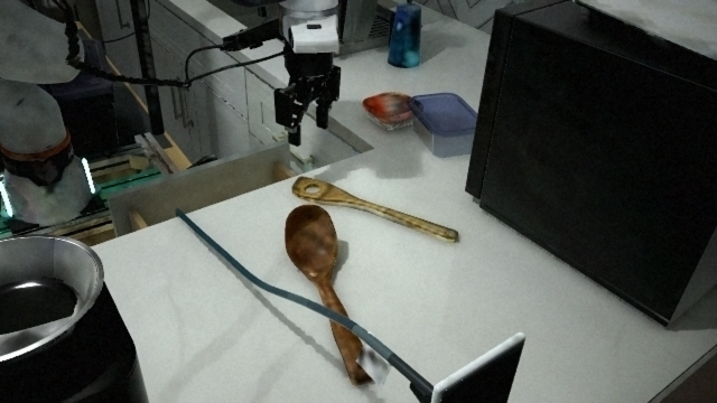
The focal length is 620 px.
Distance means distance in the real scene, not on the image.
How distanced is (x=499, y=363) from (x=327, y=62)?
640 mm

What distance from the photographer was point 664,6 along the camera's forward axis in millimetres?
787

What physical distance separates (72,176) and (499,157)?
803 mm

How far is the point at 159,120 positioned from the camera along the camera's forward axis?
4.978ft

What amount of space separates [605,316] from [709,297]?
0.554ft

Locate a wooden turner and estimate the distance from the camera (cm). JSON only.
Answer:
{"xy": [346, 199], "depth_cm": 101.1}

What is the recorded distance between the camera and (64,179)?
116.4 centimetres

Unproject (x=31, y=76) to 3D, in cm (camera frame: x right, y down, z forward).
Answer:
(-53.3, -20.4, 100.5)

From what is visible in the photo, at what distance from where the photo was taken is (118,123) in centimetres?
157.1

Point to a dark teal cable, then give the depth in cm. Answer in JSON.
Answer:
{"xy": [375, 366], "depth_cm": 49.6}

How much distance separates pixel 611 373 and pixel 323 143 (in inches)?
31.49

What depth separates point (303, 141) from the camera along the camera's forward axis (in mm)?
1449

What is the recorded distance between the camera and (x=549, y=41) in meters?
0.796

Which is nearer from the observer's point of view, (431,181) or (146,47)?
(431,181)

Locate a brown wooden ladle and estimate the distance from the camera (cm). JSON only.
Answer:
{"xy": [315, 263], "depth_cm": 88.8}

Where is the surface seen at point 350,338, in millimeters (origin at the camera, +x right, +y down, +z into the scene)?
(-10, 171, 766)

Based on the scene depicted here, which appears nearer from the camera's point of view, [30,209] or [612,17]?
[612,17]

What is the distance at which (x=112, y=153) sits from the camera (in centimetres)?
140.0

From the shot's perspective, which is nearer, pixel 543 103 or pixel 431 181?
pixel 543 103

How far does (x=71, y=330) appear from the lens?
0.418 m
